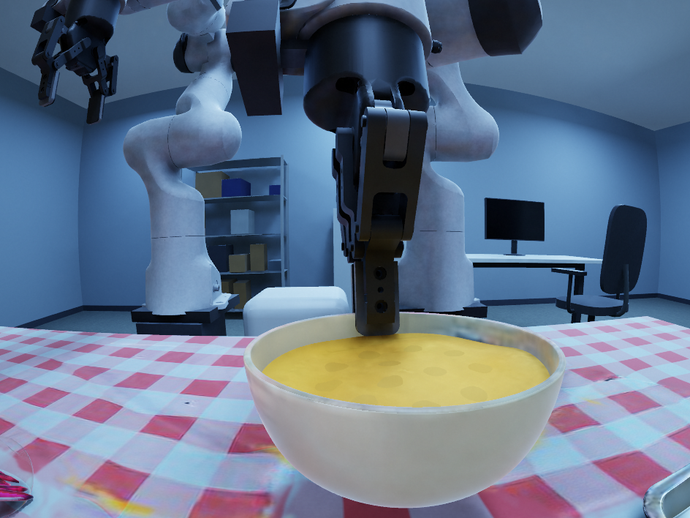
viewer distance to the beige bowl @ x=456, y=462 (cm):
7.1
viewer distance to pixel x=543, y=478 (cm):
15.7
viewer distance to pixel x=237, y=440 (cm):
21.9
